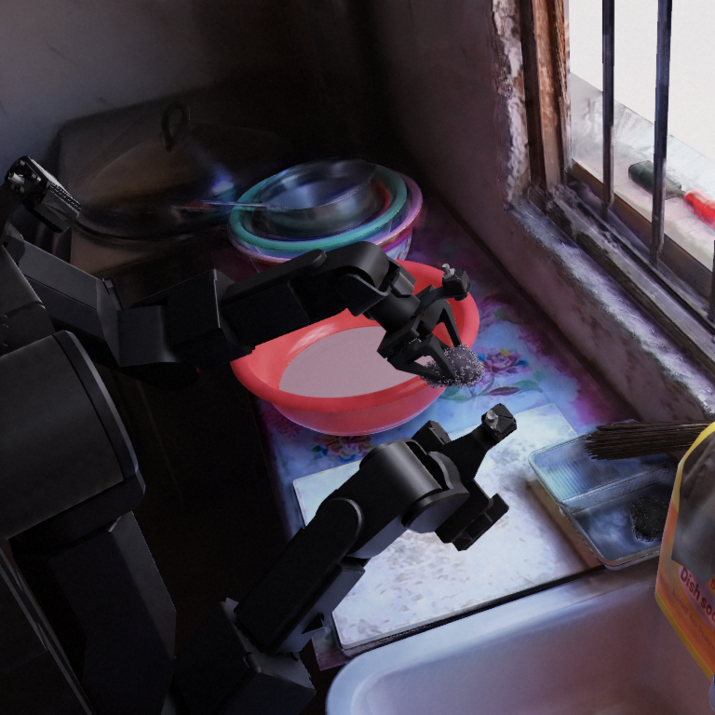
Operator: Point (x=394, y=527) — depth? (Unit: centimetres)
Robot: 82.9 centimeters.
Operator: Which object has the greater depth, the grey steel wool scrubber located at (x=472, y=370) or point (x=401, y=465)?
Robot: The grey steel wool scrubber located at (x=472, y=370).
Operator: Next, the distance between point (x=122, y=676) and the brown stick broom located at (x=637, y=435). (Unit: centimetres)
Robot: 66.6 centimeters.
